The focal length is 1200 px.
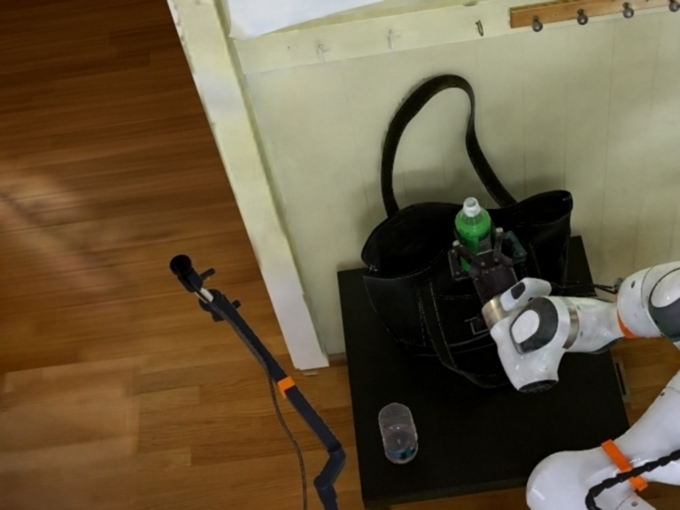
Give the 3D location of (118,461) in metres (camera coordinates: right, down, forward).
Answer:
(-0.555, 0.518, 3.001)

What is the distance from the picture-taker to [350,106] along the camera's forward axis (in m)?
2.299

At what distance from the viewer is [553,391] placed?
8.098ft

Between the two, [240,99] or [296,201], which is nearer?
[240,99]

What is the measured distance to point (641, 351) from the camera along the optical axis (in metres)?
2.989

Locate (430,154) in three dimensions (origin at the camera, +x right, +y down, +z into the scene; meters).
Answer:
(0.185, -0.205, 2.440)

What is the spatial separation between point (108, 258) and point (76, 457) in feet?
1.977

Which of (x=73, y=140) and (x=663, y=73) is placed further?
(x=73, y=140)

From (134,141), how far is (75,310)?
592 mm

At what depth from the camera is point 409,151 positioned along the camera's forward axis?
7.963ft

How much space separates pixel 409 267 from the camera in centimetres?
256.6

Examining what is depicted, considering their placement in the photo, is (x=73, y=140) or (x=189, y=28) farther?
(x=73, y=140)

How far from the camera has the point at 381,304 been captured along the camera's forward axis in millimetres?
2463

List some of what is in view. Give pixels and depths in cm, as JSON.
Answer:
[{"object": "clear plastic water bottle", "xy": [399, 451], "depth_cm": 233.5}]

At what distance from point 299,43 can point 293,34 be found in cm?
2.7

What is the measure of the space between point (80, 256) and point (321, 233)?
1.012m

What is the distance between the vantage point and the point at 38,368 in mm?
3183

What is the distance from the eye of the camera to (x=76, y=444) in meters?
3.044
